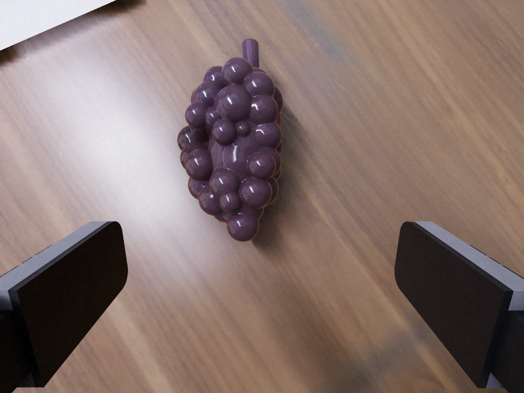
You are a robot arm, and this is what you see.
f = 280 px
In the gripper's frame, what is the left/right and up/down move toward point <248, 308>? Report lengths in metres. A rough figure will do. To line the gripper up with point <248, 308> in its own frame, it should move 0.01 m to the left and 0.10 m down.
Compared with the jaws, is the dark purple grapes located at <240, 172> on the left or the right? Pretty sure it's left.
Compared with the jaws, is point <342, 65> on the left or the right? Pretty sure it's right.
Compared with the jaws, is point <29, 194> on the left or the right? Pretty sure it's left.
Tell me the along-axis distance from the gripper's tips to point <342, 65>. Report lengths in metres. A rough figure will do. 0.17 m.
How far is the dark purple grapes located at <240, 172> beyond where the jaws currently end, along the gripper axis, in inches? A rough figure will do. It's 3 in.
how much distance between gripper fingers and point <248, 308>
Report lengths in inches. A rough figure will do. Something like 5 in.
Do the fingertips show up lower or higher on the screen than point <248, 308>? In the photo, the fingertips appear higher than point <248, 308>.
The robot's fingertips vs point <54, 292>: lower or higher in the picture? The robot's fingertips are higher in the picture.
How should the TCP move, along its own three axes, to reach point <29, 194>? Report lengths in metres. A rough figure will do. You'd move 0.18 m to the left, 0.02 m down and 0.13 m forward.
